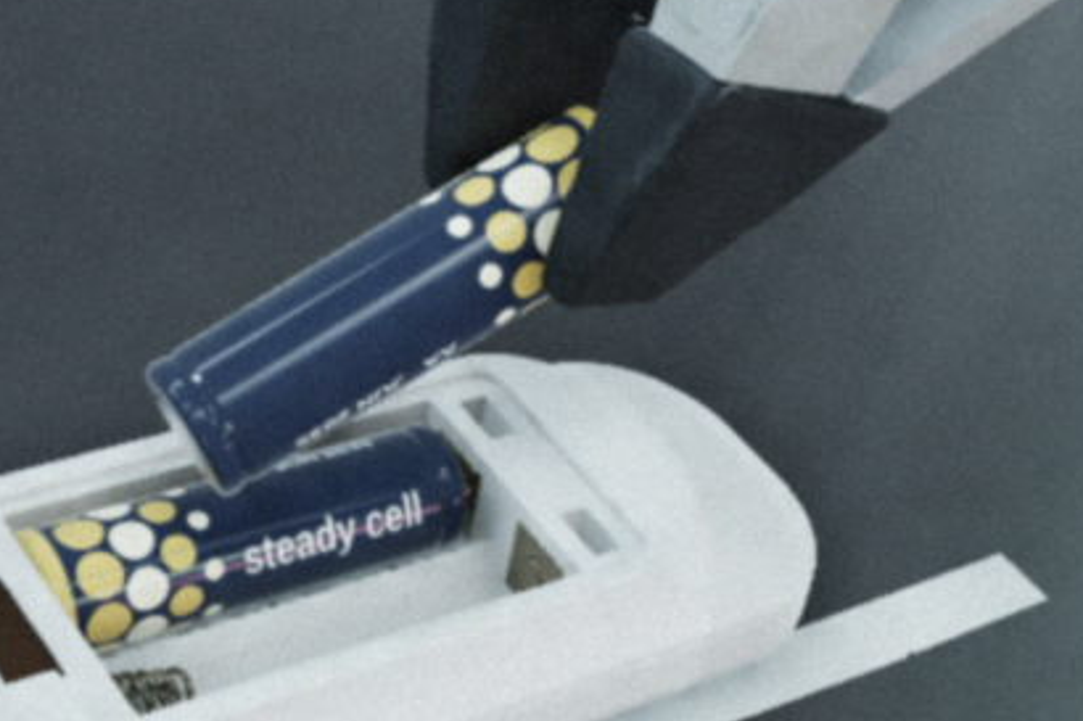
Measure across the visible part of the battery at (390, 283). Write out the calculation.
Real size ≈ 1.4 cm
Opposite edges: (362, 236), (439, 364)
Apparent size = √((439 - 362)² + (364 - 236)²) = 149 px
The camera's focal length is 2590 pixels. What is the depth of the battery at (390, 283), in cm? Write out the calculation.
Depth = focal length · real size / apparent size = 2590 · 1.4 / 149 = 24.3 cm
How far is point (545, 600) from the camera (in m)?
0.266
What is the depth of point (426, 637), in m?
0.259
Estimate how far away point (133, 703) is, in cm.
25.3
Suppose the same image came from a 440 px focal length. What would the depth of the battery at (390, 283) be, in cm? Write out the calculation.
Depth = focal length · real size / apparent size = 440 · 1.4 / 149 = 4.1 cm
